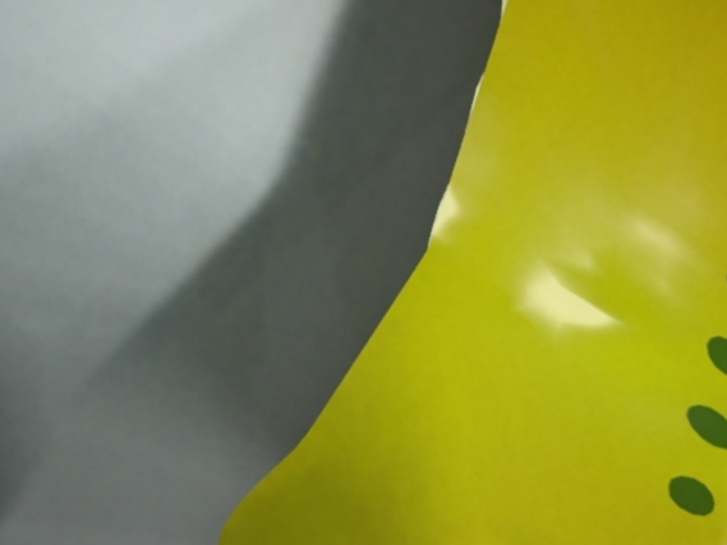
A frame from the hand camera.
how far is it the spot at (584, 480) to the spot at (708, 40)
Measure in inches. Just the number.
2.4
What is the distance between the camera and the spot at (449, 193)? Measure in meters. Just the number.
0.109
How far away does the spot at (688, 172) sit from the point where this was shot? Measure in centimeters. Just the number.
13.0
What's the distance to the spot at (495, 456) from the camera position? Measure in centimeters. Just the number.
11.5
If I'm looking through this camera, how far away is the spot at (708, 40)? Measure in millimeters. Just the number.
129
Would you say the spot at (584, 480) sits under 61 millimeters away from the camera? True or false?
False
